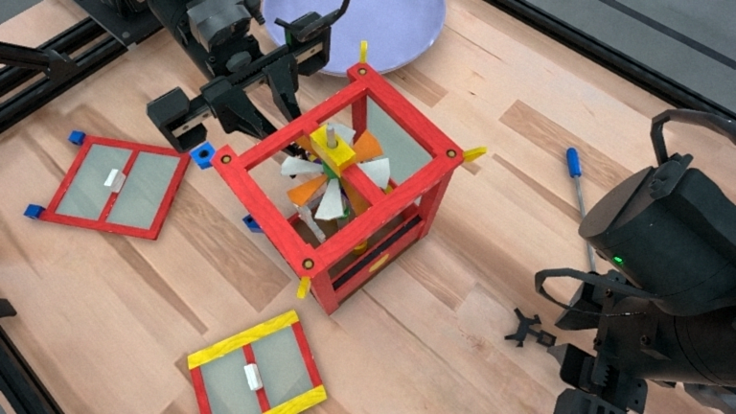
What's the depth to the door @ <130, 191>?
0.454 meters.
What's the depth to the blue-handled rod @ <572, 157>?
0.468 meters.
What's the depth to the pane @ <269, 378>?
0.373 meters.
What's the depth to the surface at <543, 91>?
0.526 meters.
